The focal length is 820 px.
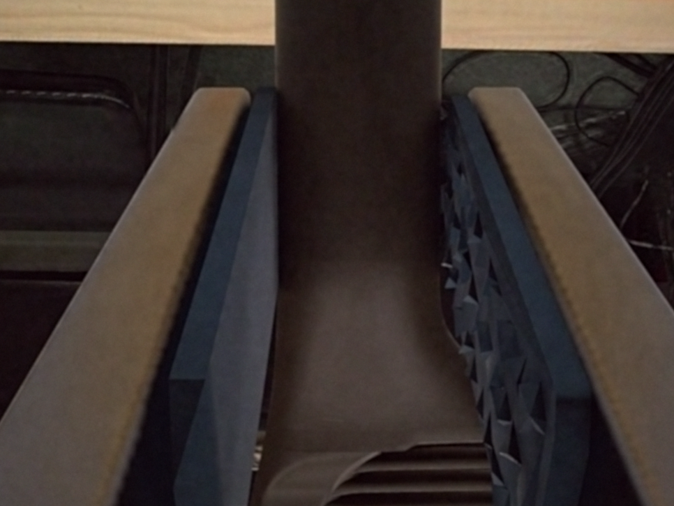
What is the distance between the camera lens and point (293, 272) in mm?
88

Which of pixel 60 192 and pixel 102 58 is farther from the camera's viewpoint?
pixel 102 58

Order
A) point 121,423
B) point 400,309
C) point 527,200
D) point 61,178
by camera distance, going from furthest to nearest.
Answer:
1. point 61,178
2. point 400,309
3. point 527,200
4. point 121,423

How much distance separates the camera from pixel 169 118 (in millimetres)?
1808

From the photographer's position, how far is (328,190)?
0.277 feet

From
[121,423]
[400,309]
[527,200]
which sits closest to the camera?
[121,423]

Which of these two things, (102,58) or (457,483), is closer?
(457,483)

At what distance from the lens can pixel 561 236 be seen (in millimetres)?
59

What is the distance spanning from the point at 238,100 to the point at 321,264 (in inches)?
0.77

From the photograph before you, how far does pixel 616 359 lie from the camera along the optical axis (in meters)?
0.046

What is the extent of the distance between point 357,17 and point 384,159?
14mm

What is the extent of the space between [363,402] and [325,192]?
0.024 metres

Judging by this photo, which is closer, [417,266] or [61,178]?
[417,266]

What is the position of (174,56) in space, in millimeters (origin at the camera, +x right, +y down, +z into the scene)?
(-308, -371, 1559)

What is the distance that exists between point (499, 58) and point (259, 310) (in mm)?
1561

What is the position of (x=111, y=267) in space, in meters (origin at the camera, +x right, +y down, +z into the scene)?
(-0.015, 0.001, 0.056)

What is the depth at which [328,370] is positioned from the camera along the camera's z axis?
0.089 meters

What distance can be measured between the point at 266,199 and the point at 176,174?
0.039ft

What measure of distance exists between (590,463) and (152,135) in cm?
89.1

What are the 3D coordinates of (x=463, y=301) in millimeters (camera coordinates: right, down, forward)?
(12, 5, 78)

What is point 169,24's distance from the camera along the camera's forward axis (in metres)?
0.357

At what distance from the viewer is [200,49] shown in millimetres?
1224

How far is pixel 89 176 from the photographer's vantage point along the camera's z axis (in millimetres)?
1006
